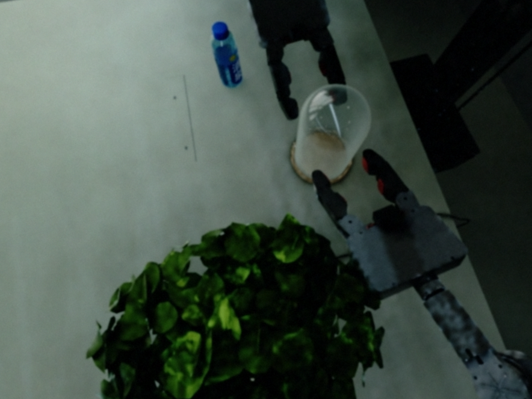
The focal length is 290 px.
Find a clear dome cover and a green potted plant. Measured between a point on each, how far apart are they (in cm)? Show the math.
Clear dome cover: at (345, 108), depth ≈ 55.4 cm
Green potted plant: at (228, 325), depth ≈ 43.5 cm
Gap across the image ≈ 40.7 cm
Depth gap = 55.4 − 43.5 = 11.9 cm
Total distance = √(gap across the image² + depth gap²) = √(40.7² + 11.9²) = 42.4 cm
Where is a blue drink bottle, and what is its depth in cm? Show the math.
Location: (231, 64)
Opposite edges: (215, 62), (238, 57)
Span in pixels = √((238 − 215)² + (62 − 57)²) = 24 px
True span ≈ 6.5 cm
Distance from the camera = focal length × true span / span in pixels = 290 × 6.5 / 24 = 78.5 cm
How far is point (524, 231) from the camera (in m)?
1.495
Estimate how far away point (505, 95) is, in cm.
174.4
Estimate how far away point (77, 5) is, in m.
1.003
